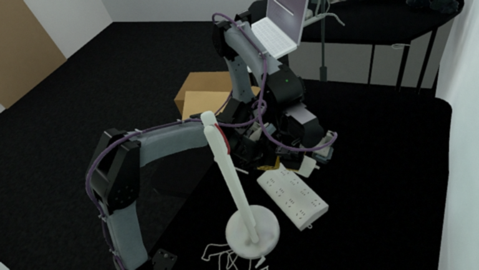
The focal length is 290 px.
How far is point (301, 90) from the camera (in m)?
0.637
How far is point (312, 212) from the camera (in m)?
0.785
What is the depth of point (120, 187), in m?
0.523
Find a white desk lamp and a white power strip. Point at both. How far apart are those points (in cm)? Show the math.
White desk lamp: pixel (241, 231), depth ≈ 81.7 cm
White power strip: pixel (285, 184), depth ≈ 86.2 cm
Gap in the image plane ≈ 18.1 cm
Depth gap = 86.2 - 81.7 = 4.5 cm
Straight-line distance = sqrt(gap in the image plane^2 + depth gap^2) = sqrt(18.1^2 + 4.5^2) = 18.7 cm
